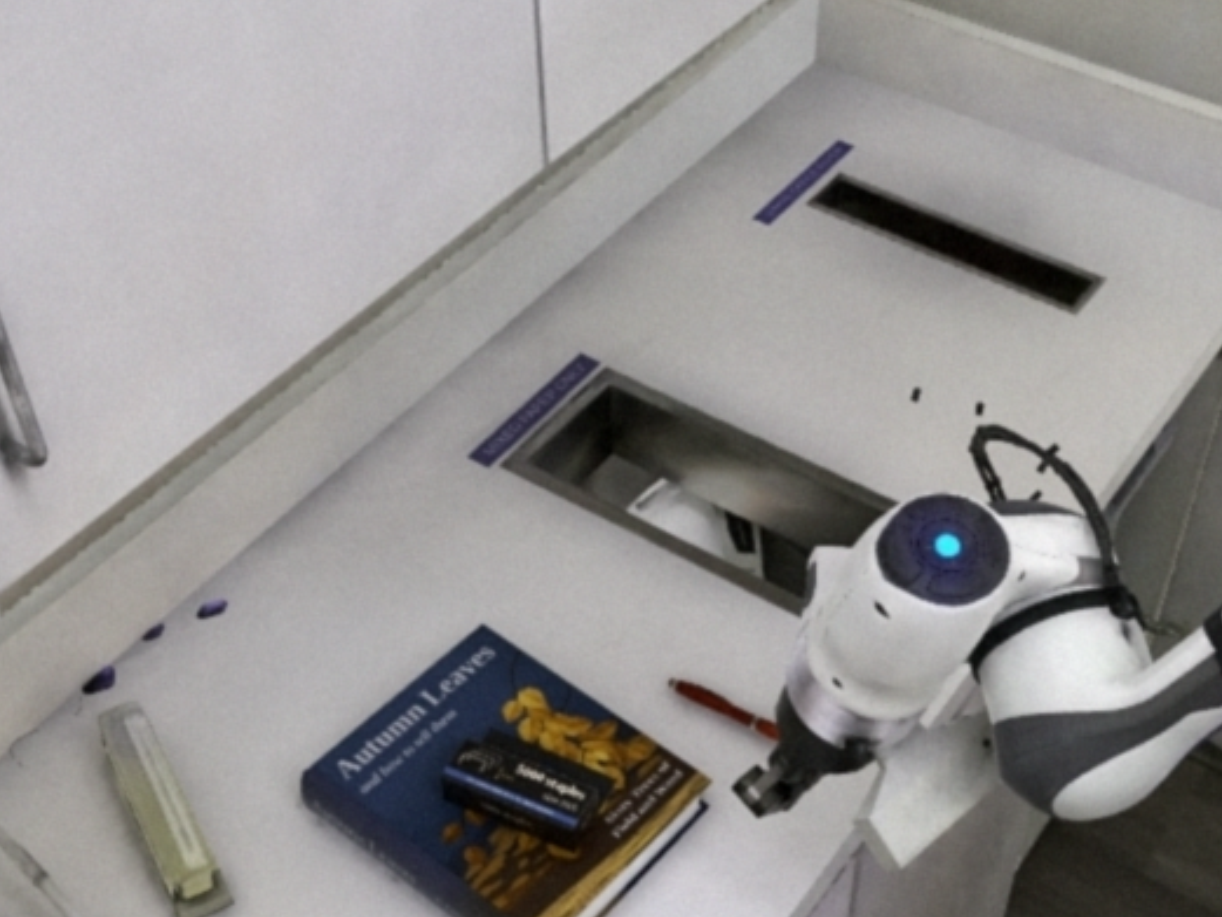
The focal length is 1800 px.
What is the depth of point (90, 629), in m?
1.423
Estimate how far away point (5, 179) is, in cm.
77.1
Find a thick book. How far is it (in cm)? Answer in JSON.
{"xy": [397, 812], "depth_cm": 131.4}
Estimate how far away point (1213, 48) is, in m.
1.828
